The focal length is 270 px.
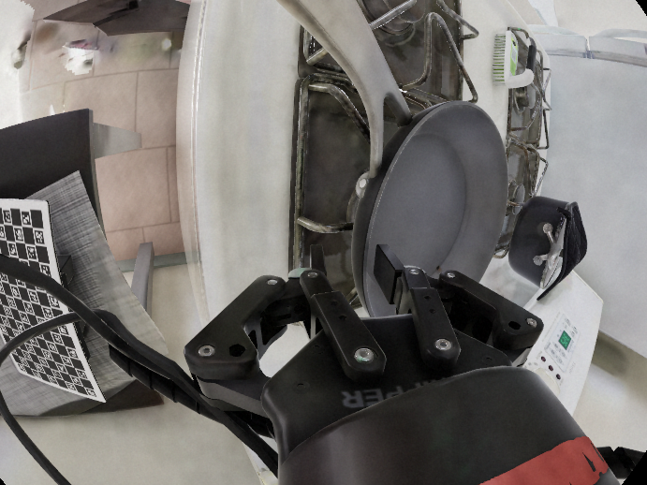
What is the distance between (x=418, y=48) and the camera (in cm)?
24.6

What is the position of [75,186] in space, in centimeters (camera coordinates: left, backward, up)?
(29.8, -22.8, 6.4)

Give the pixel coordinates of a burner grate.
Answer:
(352, 110)

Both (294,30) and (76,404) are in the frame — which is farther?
(76,404)

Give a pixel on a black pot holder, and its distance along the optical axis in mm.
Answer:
(575, 239), 319 mm

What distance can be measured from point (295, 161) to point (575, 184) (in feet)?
2.370

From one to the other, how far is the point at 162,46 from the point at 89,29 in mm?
328

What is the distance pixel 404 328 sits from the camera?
9.4cm

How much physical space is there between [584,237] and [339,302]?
0.538 metres

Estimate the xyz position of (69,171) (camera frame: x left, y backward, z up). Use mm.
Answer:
(303, -220, 82)

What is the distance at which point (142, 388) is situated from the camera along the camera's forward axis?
0.362 m

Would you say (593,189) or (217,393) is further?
(593,189)

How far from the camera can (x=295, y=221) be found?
21.7 cm

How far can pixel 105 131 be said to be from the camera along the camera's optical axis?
322 millimetres

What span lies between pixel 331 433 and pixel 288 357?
0.835 ft

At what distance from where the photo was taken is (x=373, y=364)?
0.228ft

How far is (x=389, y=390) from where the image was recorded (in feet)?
0.219

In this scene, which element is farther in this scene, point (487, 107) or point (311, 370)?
point (487, 107)

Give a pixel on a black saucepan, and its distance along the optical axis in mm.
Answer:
(536,246), 362 mm

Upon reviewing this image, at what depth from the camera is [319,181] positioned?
0.244m

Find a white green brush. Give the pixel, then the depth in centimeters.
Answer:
(500, 58), 28.6 centimeters
